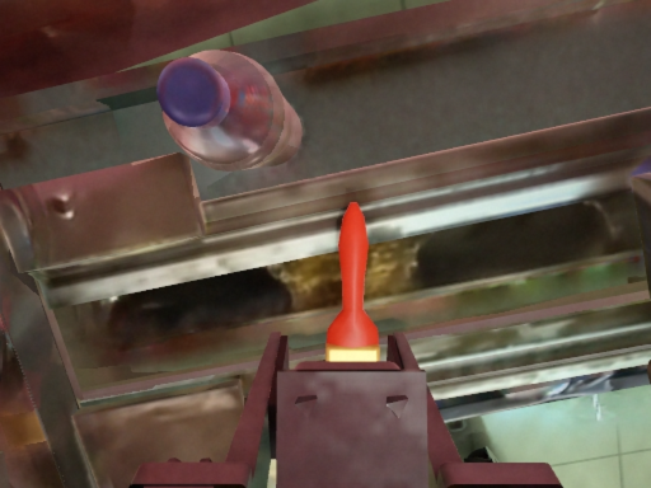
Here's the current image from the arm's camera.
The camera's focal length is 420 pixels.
Question: Can you measure the red handled paint brush @ (357, 325) to point (248, 102) in centimetres?
Answer: approx. 15.5 centimeters

Question: Can you measure point (413, 395) to point (181, 88) in centimetres?
Answer: approx. 17.5 centimeters

Question: Can you measure point (207, 107) to point (397, 450) in centimetres?
Answer: approx. 17.1 centimeters

Question: Can you measure point (361, 309) to point (243, 433) in centimetres?
Answer: approx. 16.8 centimeters

Question: Need the closer of the red handled paint brush @ (357, 325) and point (413, 395) to the camera.
Answer: point (413, 395)

Question: Does the gap between the lens and point (248, 102) exceed 10 centimeters? Yes or no?
Answer: yes

Question: Quick one: point (181, 88) nearer the lens than point (397, 450)? Yes or no?
Answer: no

Question: Is point (243, 433) less than 18 centimeters from the camera? Yes or no?
Answer: yes

